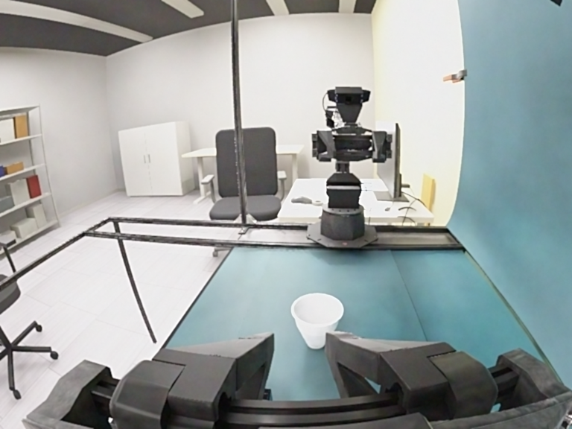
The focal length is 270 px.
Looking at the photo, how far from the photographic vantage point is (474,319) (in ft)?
1.415

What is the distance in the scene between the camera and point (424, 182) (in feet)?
5.587

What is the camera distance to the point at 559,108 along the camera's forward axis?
28.9 cm

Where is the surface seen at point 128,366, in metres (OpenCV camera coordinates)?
(-0.819, 0.792, 1.098)

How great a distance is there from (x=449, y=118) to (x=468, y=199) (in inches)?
33.15

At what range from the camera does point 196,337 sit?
44.6 centimetres

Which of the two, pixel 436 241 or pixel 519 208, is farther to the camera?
pixel 436 241

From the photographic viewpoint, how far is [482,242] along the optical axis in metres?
0.606

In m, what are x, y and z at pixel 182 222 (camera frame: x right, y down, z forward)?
(-0.391, 0.029, 0.975)

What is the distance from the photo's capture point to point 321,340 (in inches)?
15.65

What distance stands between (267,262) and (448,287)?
464 millimetres

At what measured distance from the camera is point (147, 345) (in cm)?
126.7

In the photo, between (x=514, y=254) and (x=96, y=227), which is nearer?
(x=514, y=254)

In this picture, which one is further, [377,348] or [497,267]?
[497,267]

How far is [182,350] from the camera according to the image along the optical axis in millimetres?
70

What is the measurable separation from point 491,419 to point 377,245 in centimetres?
75.0

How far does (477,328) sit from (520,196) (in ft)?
0.999

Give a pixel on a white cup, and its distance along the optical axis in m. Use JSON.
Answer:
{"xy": [325, 309], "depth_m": 0.442}
